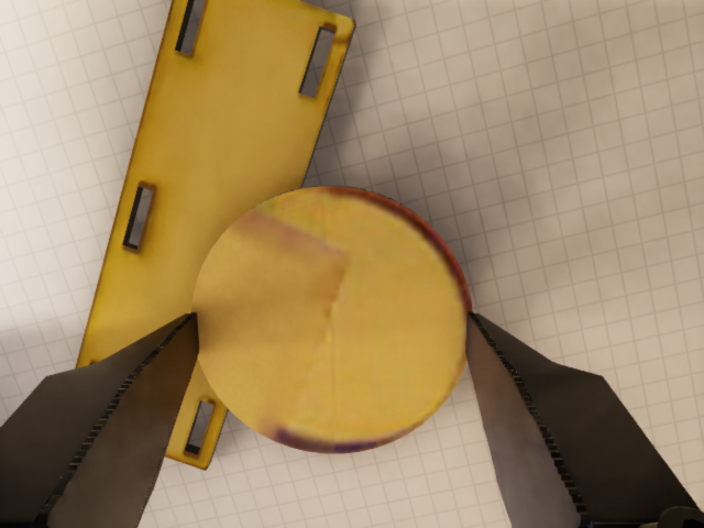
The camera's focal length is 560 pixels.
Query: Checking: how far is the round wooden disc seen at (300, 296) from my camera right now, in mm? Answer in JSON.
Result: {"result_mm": 110}
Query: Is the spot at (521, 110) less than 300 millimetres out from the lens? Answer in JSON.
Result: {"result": true}
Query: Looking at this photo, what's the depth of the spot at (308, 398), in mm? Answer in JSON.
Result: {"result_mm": 115}
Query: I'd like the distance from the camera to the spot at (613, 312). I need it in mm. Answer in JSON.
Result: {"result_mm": 119}
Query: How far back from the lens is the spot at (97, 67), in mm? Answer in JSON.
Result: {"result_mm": 116}
